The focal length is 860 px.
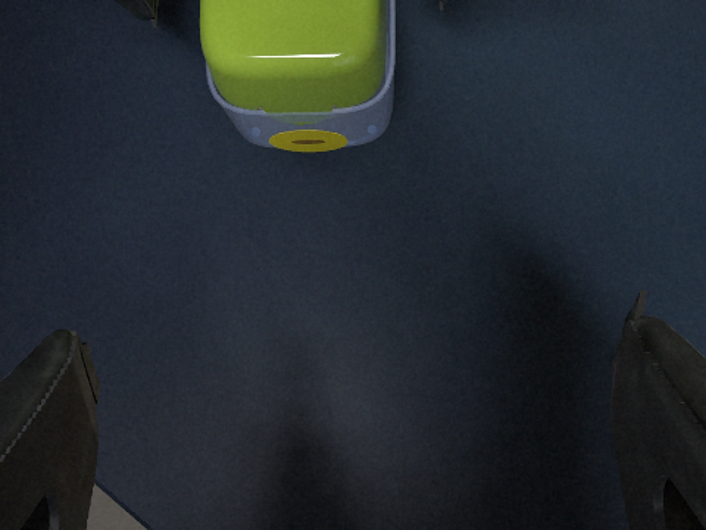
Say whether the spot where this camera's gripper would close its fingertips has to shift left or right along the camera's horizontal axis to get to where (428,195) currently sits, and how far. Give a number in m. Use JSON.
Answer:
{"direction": "right", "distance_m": 0.020}

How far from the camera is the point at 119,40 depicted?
247 mm

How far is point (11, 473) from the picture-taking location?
0.272ft

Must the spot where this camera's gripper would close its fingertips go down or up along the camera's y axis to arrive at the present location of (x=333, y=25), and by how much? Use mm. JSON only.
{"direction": "up", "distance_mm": 63}

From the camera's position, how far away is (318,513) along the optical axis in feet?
0.715

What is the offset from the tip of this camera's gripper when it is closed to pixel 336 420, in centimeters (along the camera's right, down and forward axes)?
(-0.5, 2.9, 11.3)

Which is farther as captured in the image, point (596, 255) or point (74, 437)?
point (596, 255)

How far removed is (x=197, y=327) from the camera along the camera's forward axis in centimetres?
22.9

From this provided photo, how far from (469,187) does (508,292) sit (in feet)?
0.099

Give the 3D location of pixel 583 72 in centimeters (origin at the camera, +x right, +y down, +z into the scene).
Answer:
(6.4, -5.3, 23.6)

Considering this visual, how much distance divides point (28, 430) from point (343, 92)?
125 mm

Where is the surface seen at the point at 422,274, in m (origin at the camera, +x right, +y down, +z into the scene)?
(0.019, 0.003, 0.228)

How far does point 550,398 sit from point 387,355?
0.043 metres

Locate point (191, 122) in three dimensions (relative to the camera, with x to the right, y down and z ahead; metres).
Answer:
(-0.045, -0.040, 0.241)

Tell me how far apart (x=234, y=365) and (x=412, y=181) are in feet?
0.225

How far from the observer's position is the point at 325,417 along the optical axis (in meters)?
0.222

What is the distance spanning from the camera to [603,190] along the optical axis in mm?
229

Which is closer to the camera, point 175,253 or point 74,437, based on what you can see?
point 74,437

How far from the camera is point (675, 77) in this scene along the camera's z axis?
234 millimetres

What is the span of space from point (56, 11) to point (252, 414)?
0.130 meters

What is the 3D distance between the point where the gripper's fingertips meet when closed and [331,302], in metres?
0.119

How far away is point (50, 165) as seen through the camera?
0.241 metres

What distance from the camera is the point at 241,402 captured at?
22.5cm

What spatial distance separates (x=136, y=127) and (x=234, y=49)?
0.221 ft

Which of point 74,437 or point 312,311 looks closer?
point 74,437
